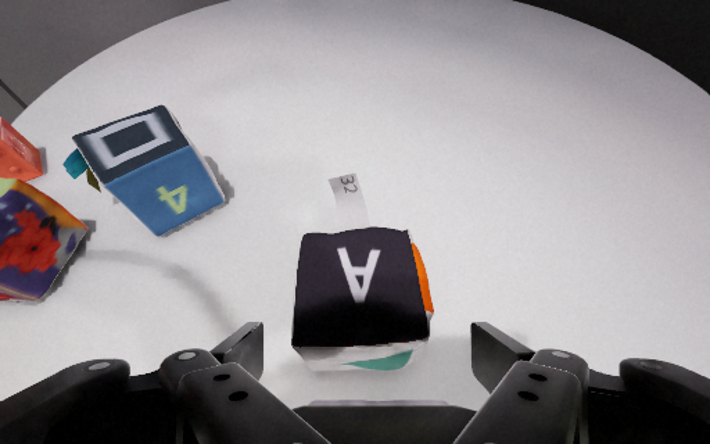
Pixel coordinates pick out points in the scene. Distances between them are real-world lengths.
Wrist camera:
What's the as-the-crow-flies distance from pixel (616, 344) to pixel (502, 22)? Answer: approximately 61.3 centimetres
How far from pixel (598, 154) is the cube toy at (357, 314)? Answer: approximately 37.4 centimetres
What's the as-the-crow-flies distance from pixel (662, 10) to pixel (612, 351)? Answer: approximately 71.3 centimetres
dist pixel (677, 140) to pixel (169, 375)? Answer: approximately 55.6 centimetres
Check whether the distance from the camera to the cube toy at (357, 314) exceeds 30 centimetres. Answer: no
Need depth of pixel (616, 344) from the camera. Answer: approximately 22.8 centimetres
